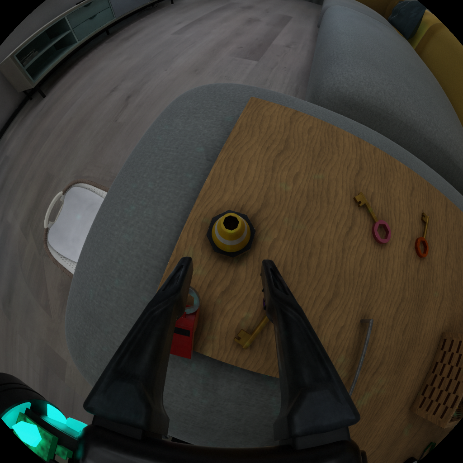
gripper proximity winner the pink-headed key at (380, 222) vs the orange-headed key at (426, 219):
the pink-headed key
the yellow cone offset left or right of the fingertips:
left 0.3 centimetres
fingertip plane to the point at (452, 244):
5.2 centimetres
claw tip to the point at (408, 259) distance:
18.5 centimetres
